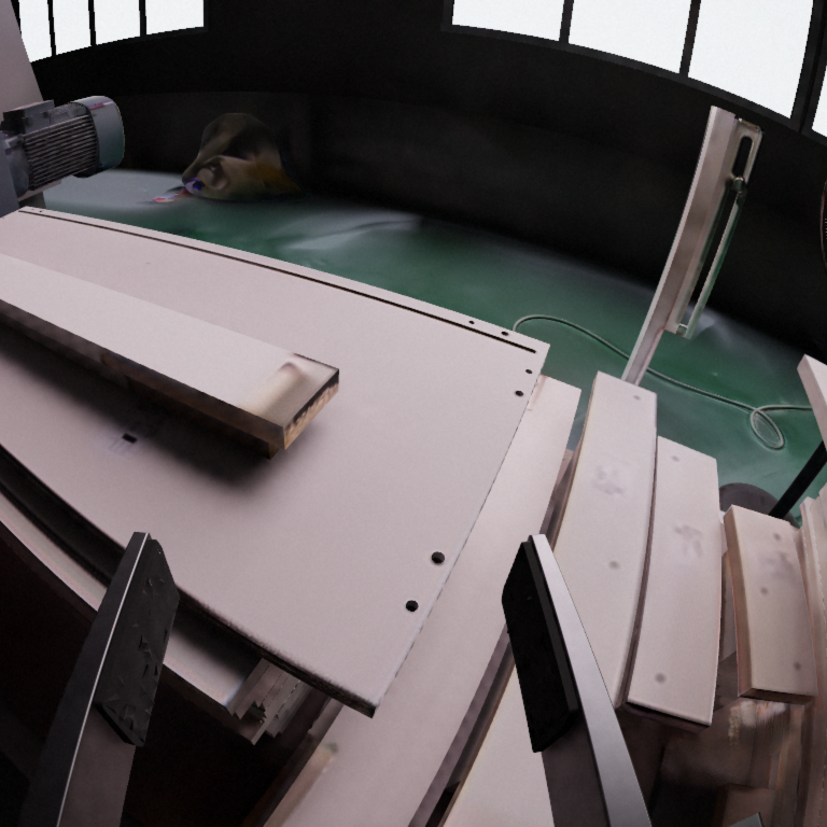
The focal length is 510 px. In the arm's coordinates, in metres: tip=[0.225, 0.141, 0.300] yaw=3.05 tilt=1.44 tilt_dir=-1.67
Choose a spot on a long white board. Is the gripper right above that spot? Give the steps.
Long white board: at (118, 332)
Spot straight below the gripper: (331, 755)
Gap right in the image ≈ -0.163 m
Gap up in the image ≈ 0.228 m
Image right, in the arm's axes = (cos(yaw), sin(yaw)) = (cos(3.05), sin(3.05)) = (-0.996, 0.091)
Image up, in the arm's axes = (-sin(yaw), cos(yaw)) = (-0.091, -0.996)
Move = gap right × image right + gap up × image up = -0.163 × (-0.996, 0.091) + 0.228 × (-0.091, -0.996) = (0.142, -0.242) m
Target = tip + move = (0.225, 0.141) + (0.142, -0.242) = (0.367, -0.101) m
Length of the move = √(0.142² + (-0.242)²) = 0.281 m
Lined up (within 0.02 m)? 0.281 ≥ 0.02, so no
